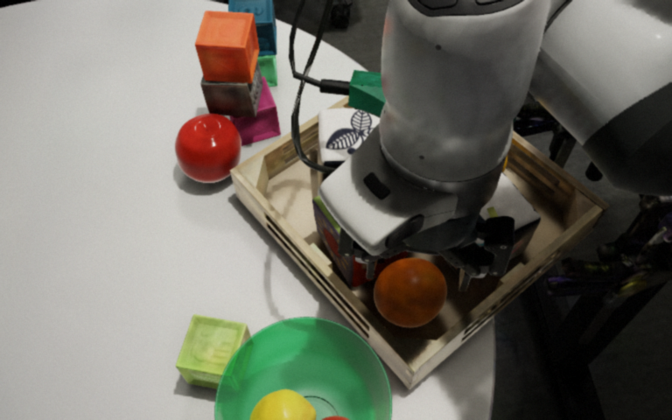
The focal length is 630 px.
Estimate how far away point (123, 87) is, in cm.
85.1
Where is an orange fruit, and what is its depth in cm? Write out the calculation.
Location: (405, 289)
Opposite edges: (373, 292), (447, 292)
Size in pixels = 447 - 373 = 74 px
True size: about 7.2 cm
Distance = focal length * true size / size in pixels = 630 * 7.2 / 74 = 61.3 cm
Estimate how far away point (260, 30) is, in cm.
77.0
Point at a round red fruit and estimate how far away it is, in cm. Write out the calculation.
Location: (199, 158)
Opposite edges: (208, 113), (208, 182)
Size in pixels = 182 - 113 = 69 px
True size: about 8.0 cm
Distance = focal length * true size / size in pixels = 630 * 8.0 / 69 = 73.0 cm
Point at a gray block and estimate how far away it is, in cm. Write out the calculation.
Location: (230, 101)
Opposite edges: (205, 102), (262, 87)
Size in pixels = sqrt((262 - 205)^2 + (102 - 87)^2) = 59 px
True size: about 7.4 cm
Distance = focal length * true size / size in pixels = 630 * 7.4 / 59 = 79.0 cm
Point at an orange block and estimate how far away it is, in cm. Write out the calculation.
Location: (227, 60)
Opposite edges: (224, 81), (229, 12)
Size in pixels = sqrt((229 - 224)^2 + (81 - 12)^2) = 69 px
True size: about 7.4 cm
Distance = focal length * true size / size in pixels = 630 * 7.4 / 69 = 67.6 cm
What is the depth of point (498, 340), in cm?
140.9
